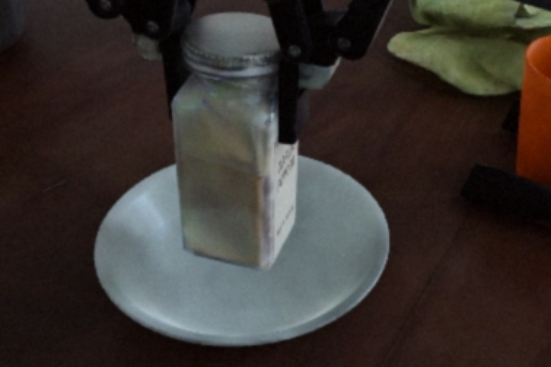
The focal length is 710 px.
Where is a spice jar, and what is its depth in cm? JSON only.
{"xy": [255, 188], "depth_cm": 28.7}
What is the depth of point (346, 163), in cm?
44.8
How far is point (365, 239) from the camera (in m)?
0.351
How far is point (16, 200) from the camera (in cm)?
39.9
